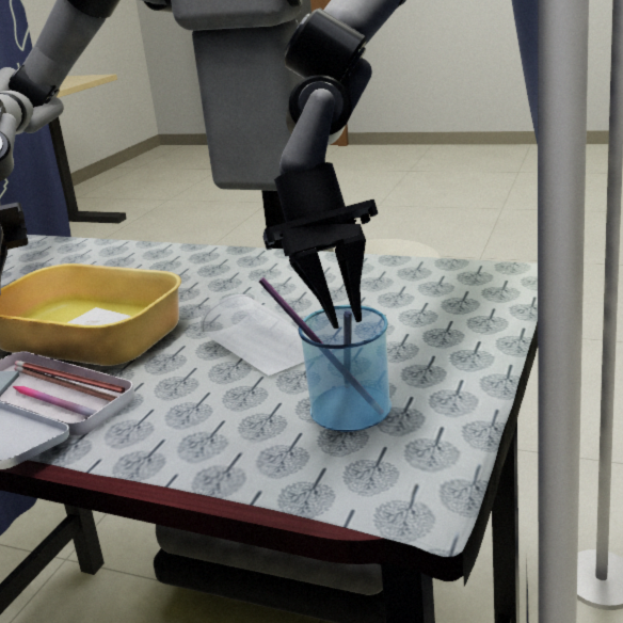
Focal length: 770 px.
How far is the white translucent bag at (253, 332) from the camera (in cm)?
92.3
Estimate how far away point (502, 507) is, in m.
1.181
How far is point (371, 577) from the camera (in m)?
1.332
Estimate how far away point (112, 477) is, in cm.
72.8
